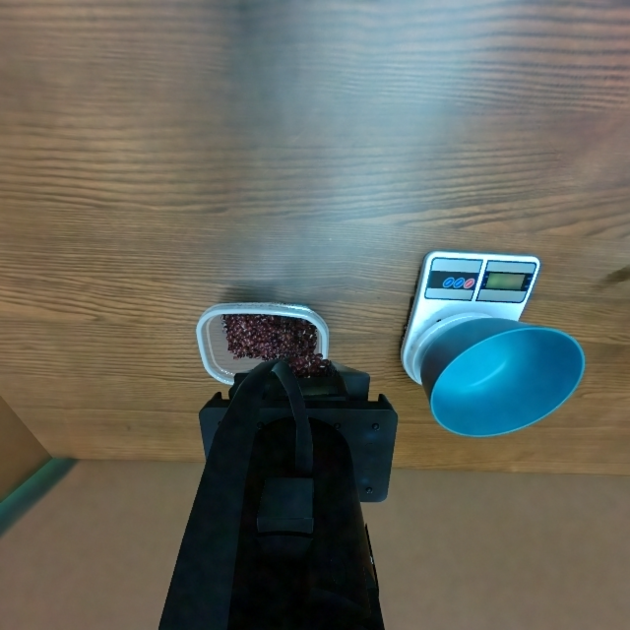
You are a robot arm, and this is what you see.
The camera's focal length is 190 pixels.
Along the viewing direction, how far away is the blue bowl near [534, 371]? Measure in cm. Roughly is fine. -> 26 cm
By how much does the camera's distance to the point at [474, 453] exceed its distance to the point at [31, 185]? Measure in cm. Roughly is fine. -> 21 cm
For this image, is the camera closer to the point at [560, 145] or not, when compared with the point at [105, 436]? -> Yes
